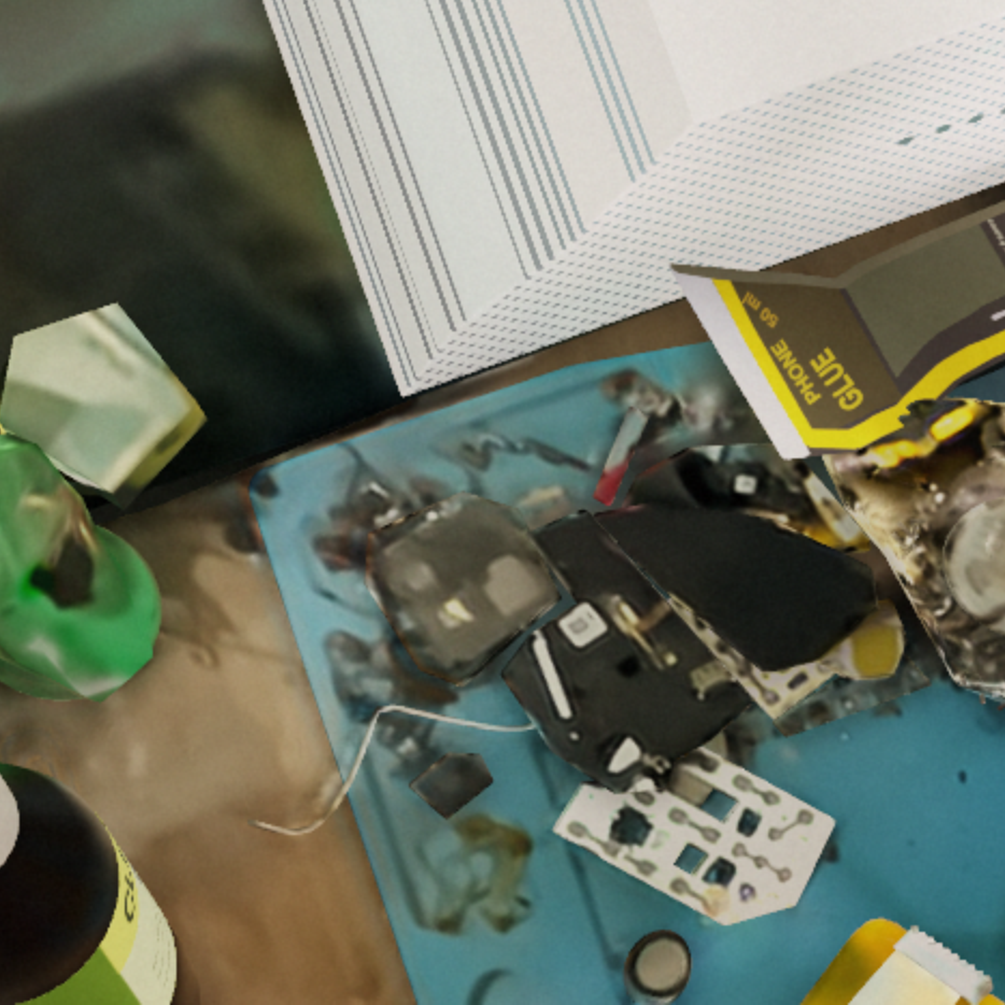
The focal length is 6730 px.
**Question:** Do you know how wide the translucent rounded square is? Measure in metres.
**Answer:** About 0.04 m

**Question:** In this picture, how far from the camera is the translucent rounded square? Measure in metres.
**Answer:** About 1.64 m

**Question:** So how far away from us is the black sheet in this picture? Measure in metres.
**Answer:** About 1.63 m

